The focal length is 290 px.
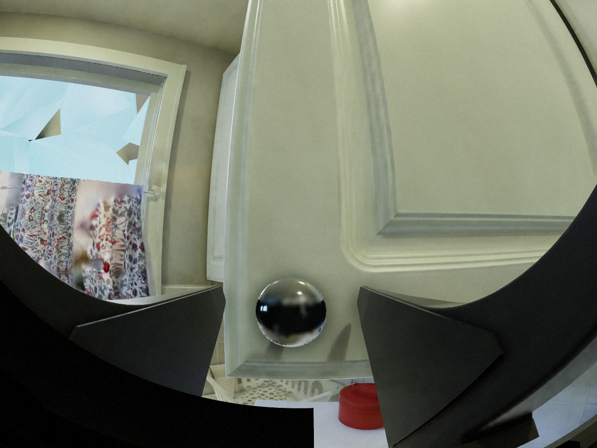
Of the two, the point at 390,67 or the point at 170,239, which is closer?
the point at 390,67

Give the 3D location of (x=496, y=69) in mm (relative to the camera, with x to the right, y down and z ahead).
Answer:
(150, -117, 158)

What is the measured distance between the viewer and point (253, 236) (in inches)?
5.53

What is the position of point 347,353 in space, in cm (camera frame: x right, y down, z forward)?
(2.4, 6.5, 13.2)

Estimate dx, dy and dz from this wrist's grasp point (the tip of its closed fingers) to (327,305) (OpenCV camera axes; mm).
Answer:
(17, 8, 8)

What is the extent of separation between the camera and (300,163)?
5.73 inches

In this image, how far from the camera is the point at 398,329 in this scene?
77 mm

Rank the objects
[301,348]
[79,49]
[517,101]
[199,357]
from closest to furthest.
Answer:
[199,357]
[301,348]
[517,101]
[79,49]

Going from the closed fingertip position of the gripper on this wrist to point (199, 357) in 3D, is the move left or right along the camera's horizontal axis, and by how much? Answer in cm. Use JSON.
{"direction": "left", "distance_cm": 3.3}

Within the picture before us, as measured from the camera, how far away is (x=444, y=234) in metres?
0.15

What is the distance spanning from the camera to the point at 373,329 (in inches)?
3.98

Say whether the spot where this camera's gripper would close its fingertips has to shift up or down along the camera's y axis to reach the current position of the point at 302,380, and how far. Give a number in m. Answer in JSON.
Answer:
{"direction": "down", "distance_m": 0.575}

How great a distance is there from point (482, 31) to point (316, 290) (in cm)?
24.0

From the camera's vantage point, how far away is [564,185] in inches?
5.69

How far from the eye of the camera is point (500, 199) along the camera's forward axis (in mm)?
143

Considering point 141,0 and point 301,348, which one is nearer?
point 301,348

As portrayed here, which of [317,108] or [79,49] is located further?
[79,49]

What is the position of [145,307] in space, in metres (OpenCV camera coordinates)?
(-0.038, 0.021, 0.061)

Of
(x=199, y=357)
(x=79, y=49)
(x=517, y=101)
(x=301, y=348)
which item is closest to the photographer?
(x=199, y=357)

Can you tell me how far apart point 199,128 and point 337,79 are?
1.07 metres

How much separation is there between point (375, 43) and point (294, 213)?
0.13 metres

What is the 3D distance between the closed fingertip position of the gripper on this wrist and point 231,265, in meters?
0.04

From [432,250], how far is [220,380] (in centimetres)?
98.9

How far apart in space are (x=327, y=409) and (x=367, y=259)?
0.57 metres

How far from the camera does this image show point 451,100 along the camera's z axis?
5.99 inches

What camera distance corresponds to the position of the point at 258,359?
132mm

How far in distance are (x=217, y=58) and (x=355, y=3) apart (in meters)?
1.24
